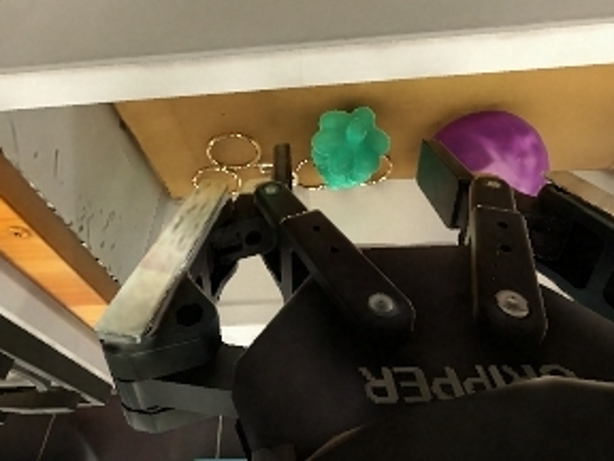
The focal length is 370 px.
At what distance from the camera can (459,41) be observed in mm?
95

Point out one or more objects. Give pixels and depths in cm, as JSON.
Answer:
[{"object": "green toy grapes", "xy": [346, 135], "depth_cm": 18.6}]

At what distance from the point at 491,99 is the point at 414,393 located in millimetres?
191

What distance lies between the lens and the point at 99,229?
17.7 centimetres

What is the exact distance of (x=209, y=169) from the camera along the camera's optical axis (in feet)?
0.795

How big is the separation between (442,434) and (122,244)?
0.647 ft

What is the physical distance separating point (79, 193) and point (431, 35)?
0.514 ft

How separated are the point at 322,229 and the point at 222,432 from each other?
0.851 feet

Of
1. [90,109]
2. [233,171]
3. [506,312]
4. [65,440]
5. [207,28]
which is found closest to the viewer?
[506,312]

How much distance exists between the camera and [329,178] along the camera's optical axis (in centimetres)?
20.6

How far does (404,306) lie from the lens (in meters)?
0.077

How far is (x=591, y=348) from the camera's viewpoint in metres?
0.080

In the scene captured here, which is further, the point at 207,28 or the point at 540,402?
the point at 207,28

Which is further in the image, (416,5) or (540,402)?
(416,5)

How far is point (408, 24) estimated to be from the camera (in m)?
0.098

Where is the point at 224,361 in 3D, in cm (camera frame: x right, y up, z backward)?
(-1.8, -2.5, -8.2)

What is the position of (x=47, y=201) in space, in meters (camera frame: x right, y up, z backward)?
(-0.104, 0.014, -0.139)

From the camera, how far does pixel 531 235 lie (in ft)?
0.413
